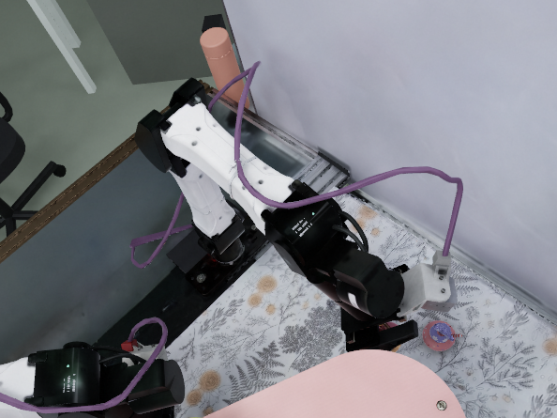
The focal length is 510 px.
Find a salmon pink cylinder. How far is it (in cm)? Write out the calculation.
Position in the image: (217, 50)
Edge pixels: (207, 62), (234, 52)
Size in the image = √((234 − 207)² + (62 − 52)²) = 29 px
True size ≈ 7.0 cm
Depth = focal length × true size / size in the image = 510 × 7.0 / 29 = 123.1 cm
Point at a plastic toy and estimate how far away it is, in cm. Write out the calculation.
Position in the image: (434, 336)
Edge pixels: (427, 323), (450, 346)
Size in the image = √((450 − 427)² + (346 − 323)²) = 33 px
True size ≈ 5.4 cm
Depth = focal length × true size / size in the image = 510 × 5.4 / 33 = 83.5 cm
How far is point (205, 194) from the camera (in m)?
0.808
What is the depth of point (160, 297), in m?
1.056
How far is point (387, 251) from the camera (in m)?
1.000
